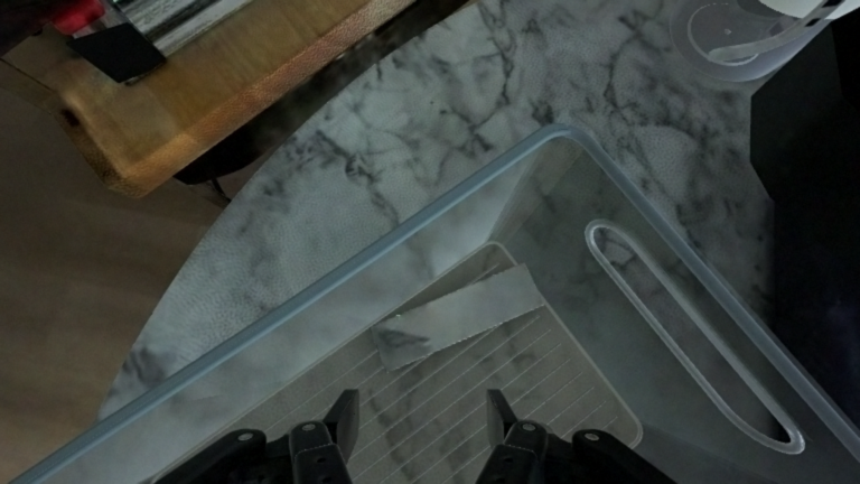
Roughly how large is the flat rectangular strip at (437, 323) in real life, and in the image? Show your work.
Physical span: about 9.6 cm
Opposite edges: (377, 350), (534, 282)
Span in the image = sqrt((534 - 377)^2 + (350 - 282)^2) = 171 px
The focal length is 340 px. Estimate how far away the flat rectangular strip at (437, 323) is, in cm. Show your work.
Distance from the camera = focal length * physical span / span in the image = 340 * 9.6 / 171 = 19.1 cm
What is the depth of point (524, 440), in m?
0.106
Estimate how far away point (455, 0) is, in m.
0.390
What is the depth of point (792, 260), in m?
0.195
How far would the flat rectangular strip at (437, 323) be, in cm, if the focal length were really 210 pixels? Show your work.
Distance from the camera = focal length * physical span / span in the image = 210 * 9.6 / 171 = 11.8 cm
